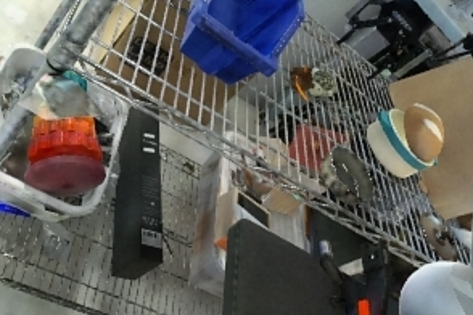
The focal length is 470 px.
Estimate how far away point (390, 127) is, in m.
0.85
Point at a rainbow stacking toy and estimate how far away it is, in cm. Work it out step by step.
Position in the image: (52, 182)
Edge pixels: (24, 176), (106, 176)
Size in the image = 106 − 24 = 82 px
True size ≈ 15.2 cm
Distance from the camera = focal length × true size ÷ size in the image = 470 × 15.2 ÷ 82 = 87.1 cm
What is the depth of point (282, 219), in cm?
129.5
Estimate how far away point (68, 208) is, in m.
0.93
